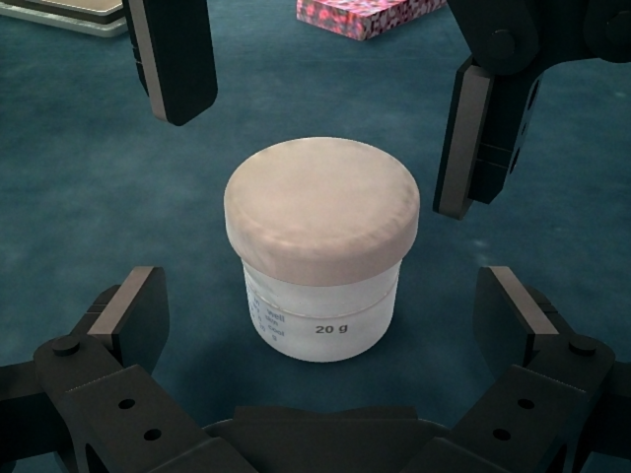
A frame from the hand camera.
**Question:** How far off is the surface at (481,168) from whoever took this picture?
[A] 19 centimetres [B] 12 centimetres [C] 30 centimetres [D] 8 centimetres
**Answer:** [B]

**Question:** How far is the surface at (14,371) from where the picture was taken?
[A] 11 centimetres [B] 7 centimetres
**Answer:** [A]

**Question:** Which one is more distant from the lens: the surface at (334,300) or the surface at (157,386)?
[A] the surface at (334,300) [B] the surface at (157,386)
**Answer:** [A]

